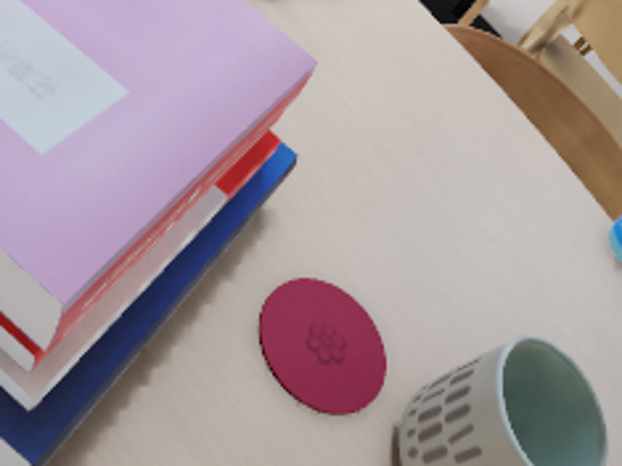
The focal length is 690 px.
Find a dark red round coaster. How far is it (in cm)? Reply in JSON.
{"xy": [313, 353], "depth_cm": 39.5}
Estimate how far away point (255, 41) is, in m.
0.34
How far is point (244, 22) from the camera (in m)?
0.34
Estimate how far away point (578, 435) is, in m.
0.36
